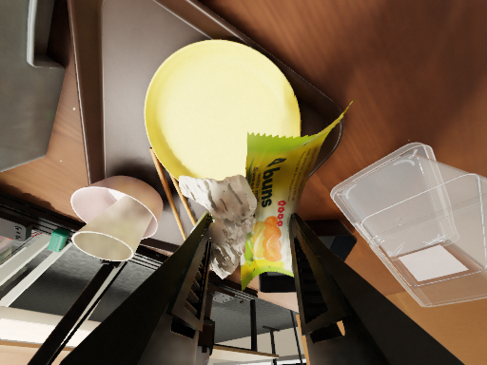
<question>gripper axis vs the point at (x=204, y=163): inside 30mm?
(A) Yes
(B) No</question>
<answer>B</answer>
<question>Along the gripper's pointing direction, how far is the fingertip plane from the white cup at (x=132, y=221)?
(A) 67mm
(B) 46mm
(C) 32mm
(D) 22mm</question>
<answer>A</answer>
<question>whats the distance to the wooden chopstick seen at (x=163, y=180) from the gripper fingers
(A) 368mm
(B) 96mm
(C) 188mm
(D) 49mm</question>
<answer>C</answer>
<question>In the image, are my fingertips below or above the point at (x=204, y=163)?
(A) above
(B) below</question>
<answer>B</answer>
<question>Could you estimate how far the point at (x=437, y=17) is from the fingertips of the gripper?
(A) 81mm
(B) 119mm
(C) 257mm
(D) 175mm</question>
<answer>C</answer>
